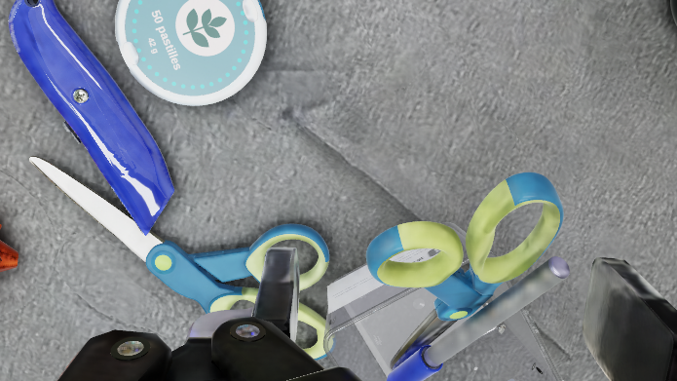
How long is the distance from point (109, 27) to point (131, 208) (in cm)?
10.0

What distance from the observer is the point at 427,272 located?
316 mm

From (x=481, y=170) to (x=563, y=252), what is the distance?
0.079 m

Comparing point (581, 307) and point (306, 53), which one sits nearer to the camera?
point (306, 53)

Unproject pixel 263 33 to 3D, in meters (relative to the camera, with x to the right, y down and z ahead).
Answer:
(-0.039, -0.082, 0.357)

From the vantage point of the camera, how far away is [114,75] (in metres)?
0.379

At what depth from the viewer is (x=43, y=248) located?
0.404 m

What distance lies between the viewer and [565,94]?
0.403 metres

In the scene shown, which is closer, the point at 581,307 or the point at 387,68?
the point at 387,68

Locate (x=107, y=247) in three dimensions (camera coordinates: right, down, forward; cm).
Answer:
(-13.7, 3.4, 40.7)

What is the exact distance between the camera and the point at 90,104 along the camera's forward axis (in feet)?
1.207

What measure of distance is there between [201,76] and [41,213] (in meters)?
0.130

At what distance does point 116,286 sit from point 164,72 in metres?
0.139

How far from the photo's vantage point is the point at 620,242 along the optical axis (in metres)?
0.432

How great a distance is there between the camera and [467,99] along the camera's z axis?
1.306 ft

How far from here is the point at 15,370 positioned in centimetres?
42.4

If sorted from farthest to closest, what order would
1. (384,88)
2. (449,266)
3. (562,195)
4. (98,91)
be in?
(562,195), (384,88), (98,91), (449,266)
